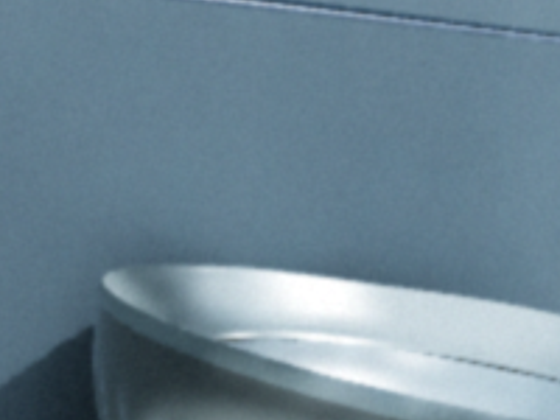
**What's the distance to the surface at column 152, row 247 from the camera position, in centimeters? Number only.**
17.5

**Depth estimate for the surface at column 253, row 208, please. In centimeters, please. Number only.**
19.0

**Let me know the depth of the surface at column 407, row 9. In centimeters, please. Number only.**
21.7

